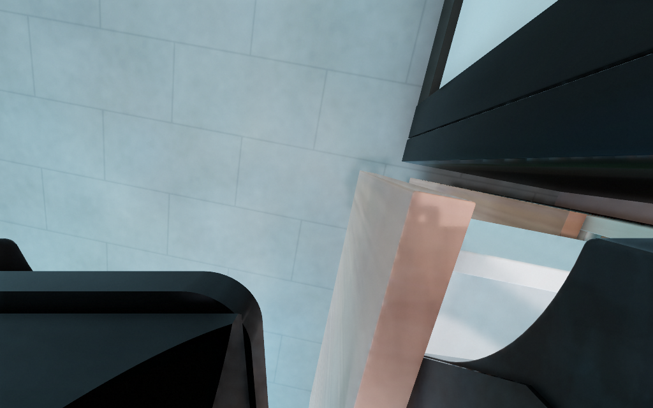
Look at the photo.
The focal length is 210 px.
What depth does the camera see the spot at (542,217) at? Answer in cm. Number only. 26
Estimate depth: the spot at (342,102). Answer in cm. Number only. 82
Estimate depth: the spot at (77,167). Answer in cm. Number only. 94
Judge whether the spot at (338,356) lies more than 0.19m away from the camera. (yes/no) No
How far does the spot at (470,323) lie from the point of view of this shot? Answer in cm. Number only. 23
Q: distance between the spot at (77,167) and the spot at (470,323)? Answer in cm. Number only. 150
